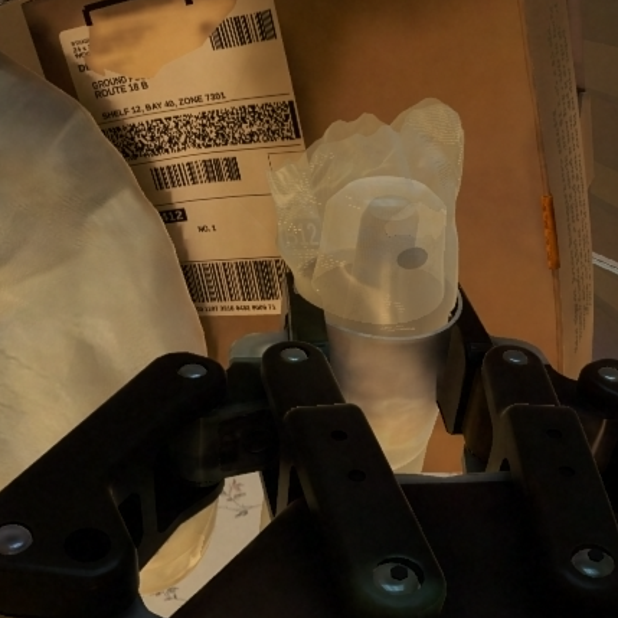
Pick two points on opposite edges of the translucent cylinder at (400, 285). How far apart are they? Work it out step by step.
Actual span ≈ 3.5 cm
Endpoints: (294, 285), (458, 285)
Span in the image = 458 - 294 = 164 px
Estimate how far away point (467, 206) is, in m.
0.30
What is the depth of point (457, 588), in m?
0.08
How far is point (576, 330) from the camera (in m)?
0.33
